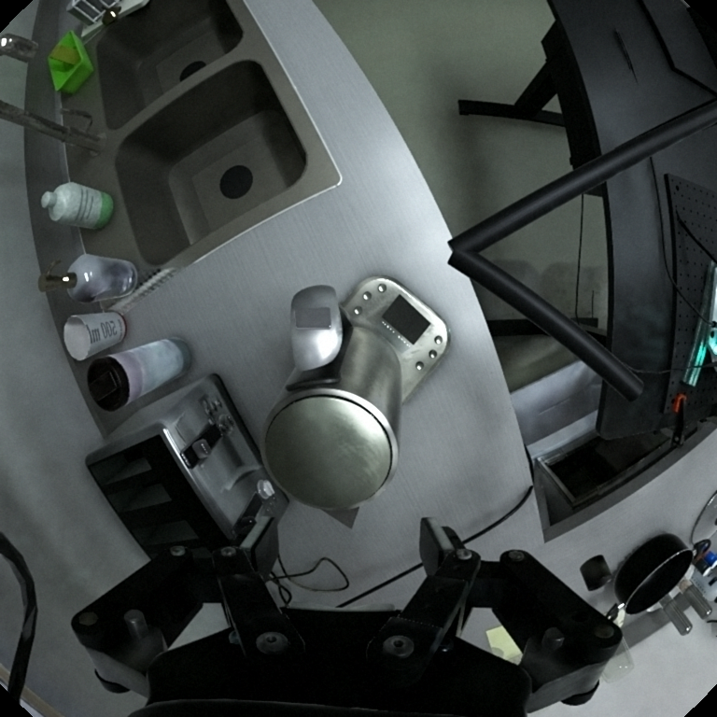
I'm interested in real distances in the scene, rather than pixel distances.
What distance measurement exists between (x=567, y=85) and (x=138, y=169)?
0.97 m

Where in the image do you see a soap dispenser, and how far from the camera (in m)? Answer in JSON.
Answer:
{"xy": [119, 281], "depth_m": 0.436}

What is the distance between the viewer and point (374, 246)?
459mm

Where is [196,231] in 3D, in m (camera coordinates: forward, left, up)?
(0.640, 0.357, 0.279)

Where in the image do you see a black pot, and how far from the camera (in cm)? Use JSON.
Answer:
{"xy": [641, 589], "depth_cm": 55.6}

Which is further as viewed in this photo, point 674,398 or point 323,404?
point 674,398

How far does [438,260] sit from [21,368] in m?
0.67

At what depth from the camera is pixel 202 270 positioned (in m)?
0.48

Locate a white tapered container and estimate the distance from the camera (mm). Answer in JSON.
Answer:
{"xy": [86, 336], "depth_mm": 455}

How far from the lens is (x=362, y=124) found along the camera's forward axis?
419 mm

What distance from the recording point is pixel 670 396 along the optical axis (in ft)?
1.44

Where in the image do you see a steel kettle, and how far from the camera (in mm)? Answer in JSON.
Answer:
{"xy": [342, 400], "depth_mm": 246}

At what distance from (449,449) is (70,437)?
627 mm

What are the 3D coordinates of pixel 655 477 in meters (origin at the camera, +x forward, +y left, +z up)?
(0.510, -0.676, -0.271)

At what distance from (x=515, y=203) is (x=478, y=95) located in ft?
4.84

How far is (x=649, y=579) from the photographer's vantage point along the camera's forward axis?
56.1 centimetres

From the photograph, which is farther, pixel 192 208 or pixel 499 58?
pixel 499 58

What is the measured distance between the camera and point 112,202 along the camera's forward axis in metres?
0.46

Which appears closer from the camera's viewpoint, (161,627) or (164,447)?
(161,627)

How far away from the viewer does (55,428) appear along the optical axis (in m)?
0.36

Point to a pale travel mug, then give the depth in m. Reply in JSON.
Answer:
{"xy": [142, 370], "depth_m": 0.377}

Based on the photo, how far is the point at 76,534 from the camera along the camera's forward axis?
318 millimetres
